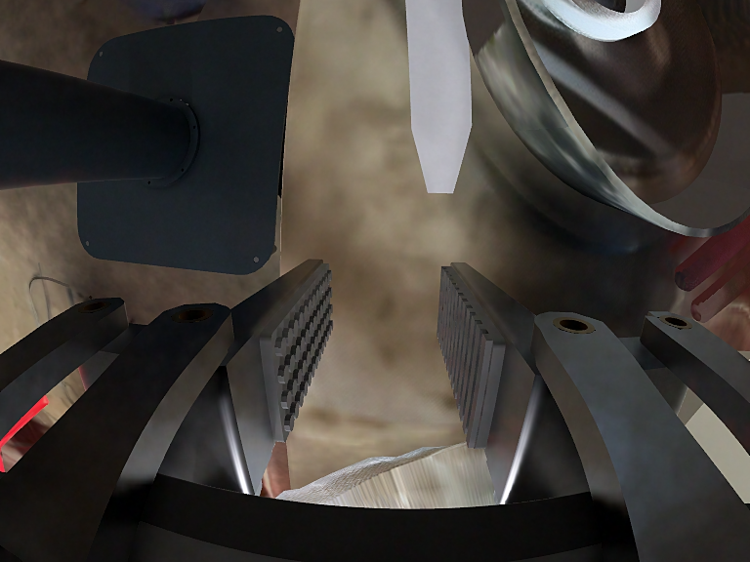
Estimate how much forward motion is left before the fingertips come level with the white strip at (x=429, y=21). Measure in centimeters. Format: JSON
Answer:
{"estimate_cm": 1.1}
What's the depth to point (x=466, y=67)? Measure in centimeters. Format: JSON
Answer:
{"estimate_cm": 9.6}
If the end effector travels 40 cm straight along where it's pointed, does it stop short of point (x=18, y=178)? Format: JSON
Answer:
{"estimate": false}
